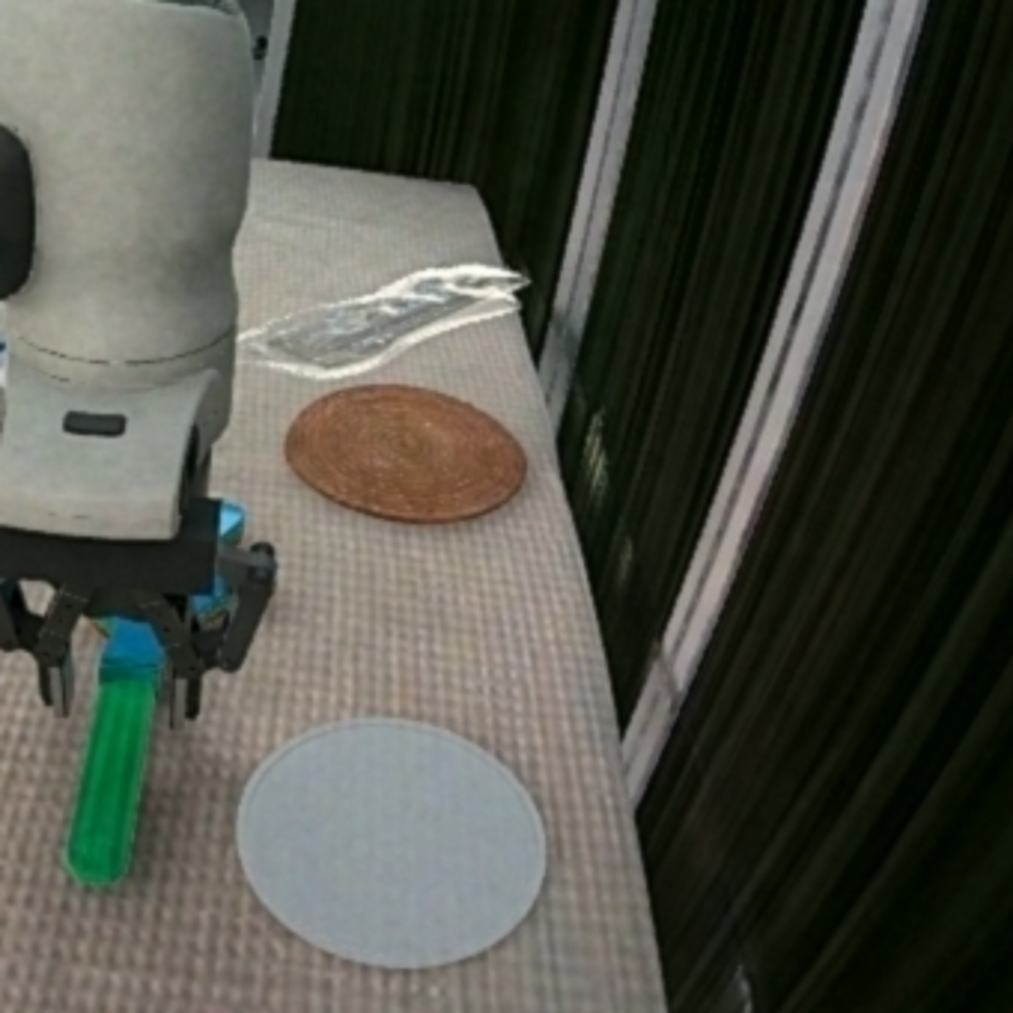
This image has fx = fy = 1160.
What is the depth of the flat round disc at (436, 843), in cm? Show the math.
Actual size ≈ 14.5 cm
Edge pixels: (238, 843), (545, 843)
Size in pixels = 545 - 238 = 307 px
Depth = focal length · actual size / size in pixels = 1160 · 14.5 / 307 = 54.8 cm
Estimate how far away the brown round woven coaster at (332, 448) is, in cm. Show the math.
Actual size ≈ 16.7 cm
Edge pixels: (283, 454), (523, 454)
Size in pixels = 523 - 283 = 240 px
Depth = focal length · actual size / size in pixels = 1160 · 16.7 / 240 = 80.7 cm
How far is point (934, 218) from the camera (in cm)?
53.7
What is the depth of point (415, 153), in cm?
142.7
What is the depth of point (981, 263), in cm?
49.9
